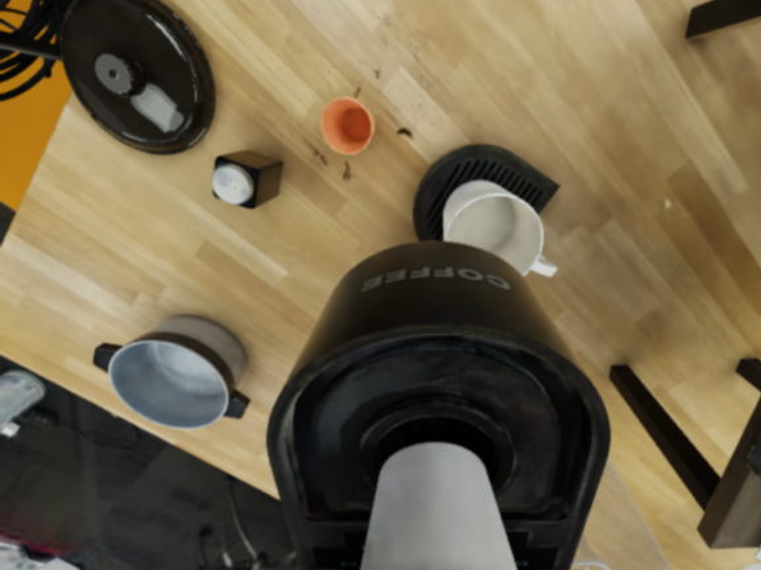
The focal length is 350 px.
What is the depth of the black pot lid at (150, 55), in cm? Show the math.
Real size ≈ 11.6 cm
Edges: (91, 115), (184, 22)
Apparent size = √((184 − 91)² + (115 − 22)²) = 132 px
Distance from the camera = focal length × real size / apparent size = 350 × 11.6 / 132 = 30.8 cm
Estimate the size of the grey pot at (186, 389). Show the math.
Real size ≈ 13.2 cm
Edges: (161, 319), (186, 430)
Apparent size = √((186 − 161)² + (430 − 319)²) = 114 px
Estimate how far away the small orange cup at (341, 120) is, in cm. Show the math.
Real size ≈ 4.8 cm
Edges: (325, 104), (366, 145)
Apparent size = √((366 − 325)² + (145 − 104)²) = 58 px
Distance from the camera = focal length × real size / apparent size = 350 × 4.8 / 58 = 29.0 cm
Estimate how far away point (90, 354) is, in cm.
44.0
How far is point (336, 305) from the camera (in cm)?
13.8
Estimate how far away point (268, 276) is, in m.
0.393
